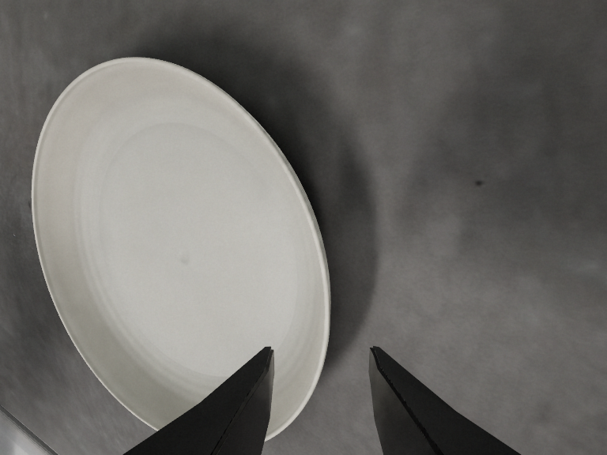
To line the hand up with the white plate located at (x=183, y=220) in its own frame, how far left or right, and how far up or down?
Left by 71mm, then up by 23mm
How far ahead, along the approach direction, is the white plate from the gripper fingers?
Around 92mm
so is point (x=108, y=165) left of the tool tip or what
Yep
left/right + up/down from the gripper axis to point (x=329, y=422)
Right by 6mm, then down by 74mm
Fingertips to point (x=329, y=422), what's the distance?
Around 94mm
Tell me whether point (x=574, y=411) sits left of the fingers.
Nope
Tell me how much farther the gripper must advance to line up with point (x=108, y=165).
Around 118mm
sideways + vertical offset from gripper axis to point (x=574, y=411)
Right by 93mm, then down by 28mm
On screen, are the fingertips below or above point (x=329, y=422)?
Above
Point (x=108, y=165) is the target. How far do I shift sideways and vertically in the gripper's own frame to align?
Left by 121mm, then up by 49mm
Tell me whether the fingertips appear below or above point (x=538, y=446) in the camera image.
Above
